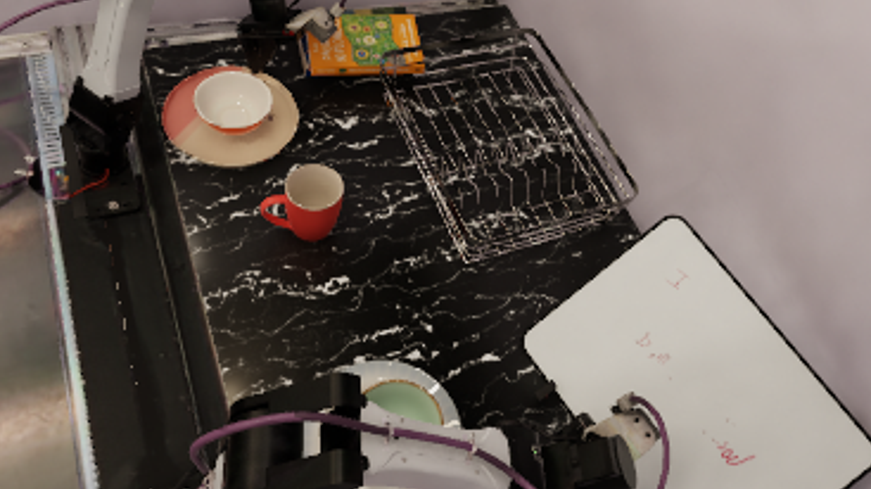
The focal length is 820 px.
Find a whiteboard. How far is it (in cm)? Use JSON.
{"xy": [746, 433], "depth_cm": 109.5}
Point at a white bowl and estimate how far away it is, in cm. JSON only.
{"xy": [224, 93], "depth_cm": 135.1}
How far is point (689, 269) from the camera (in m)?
1.154
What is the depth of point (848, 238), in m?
1.038
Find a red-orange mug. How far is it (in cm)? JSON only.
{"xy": [309, 183], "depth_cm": 124.7}
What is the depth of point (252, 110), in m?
1.358
